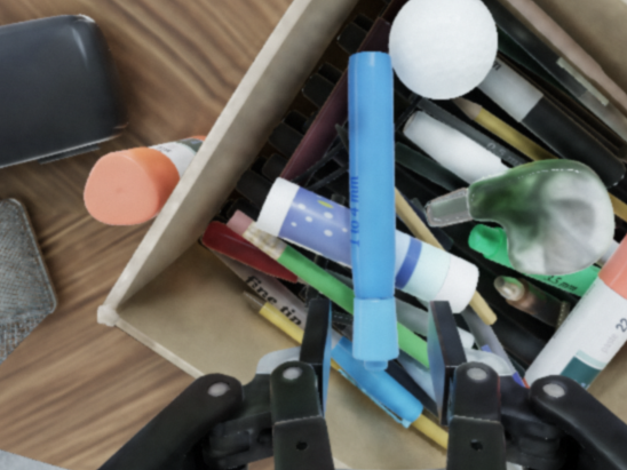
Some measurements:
the blue glue stick near (319, 228) z distance from camera (millimetres): 218
camera-nearest of the black case near (25, 79) and the spot at pixel (592, 63): spot at pixel (592, 63)
viewer distance to the white golf ball near (441, 47) (millimetres): 189
